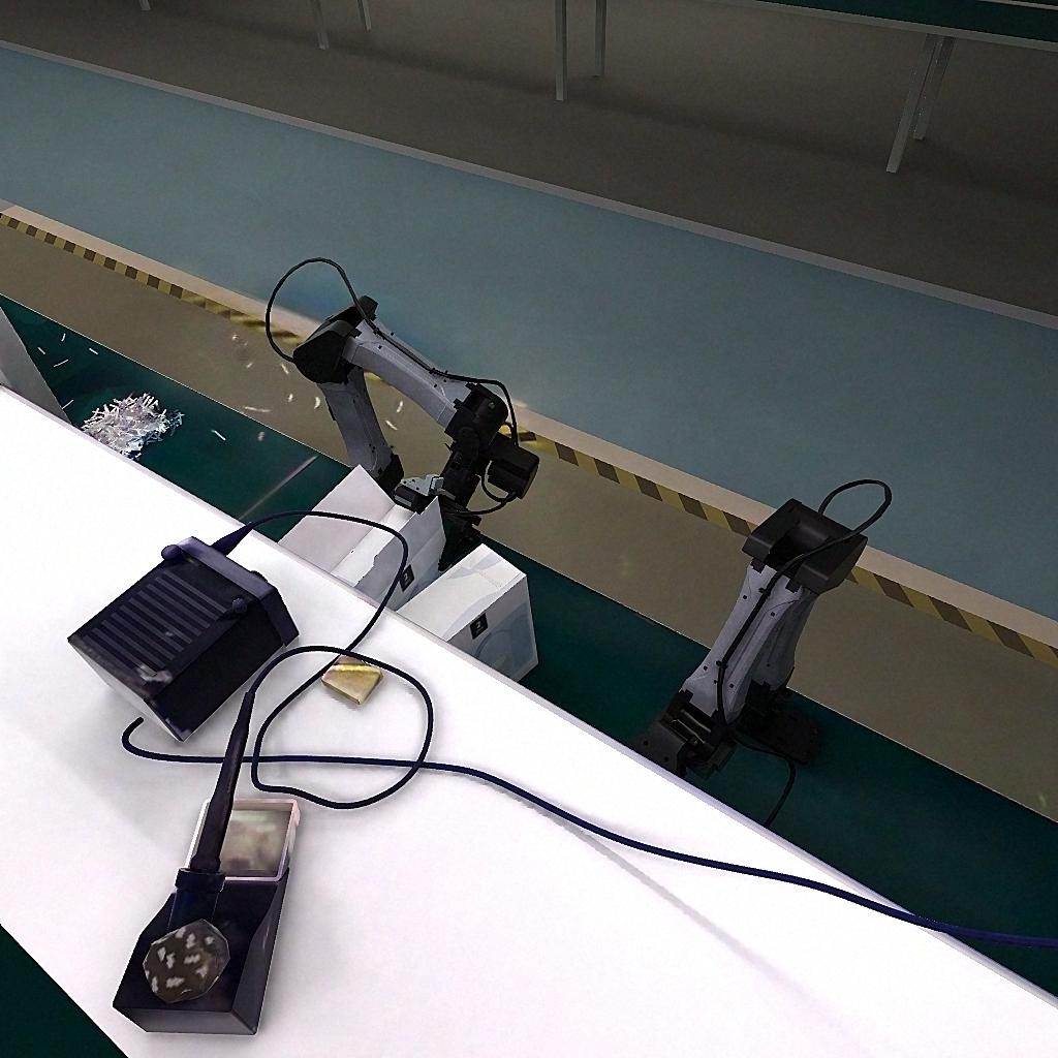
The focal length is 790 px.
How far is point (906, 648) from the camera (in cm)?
202.7
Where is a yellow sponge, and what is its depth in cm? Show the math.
Pixel: (344, 681)
Endpoints: (331, 666), (373, 690)
Size in the image = √((373 - 331)² + (690 - 666)²) = 48 px
Real size ≈ 4.4 cm
Depth = focal length × real size / size in the image = 790 × 4.4 / 48 = 72.4 cm
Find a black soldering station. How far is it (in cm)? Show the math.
Pixel: (228, 628)
Endpoints: (149, 571), (248, 678)
Size in the image = √((248 - 149)² + (678 - 571)²) = 146 px
Real size ≈ 12.6 cm
Depth = focal length × real size / size in the image = 790 × 12.6 / 146 = 68.2 cm
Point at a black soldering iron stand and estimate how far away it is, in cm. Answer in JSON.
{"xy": [208, 977], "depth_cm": 48.5}
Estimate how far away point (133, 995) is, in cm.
48.9
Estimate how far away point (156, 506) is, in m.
0.85
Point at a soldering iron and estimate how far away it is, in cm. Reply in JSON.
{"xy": [225, 789], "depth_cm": 55.1}
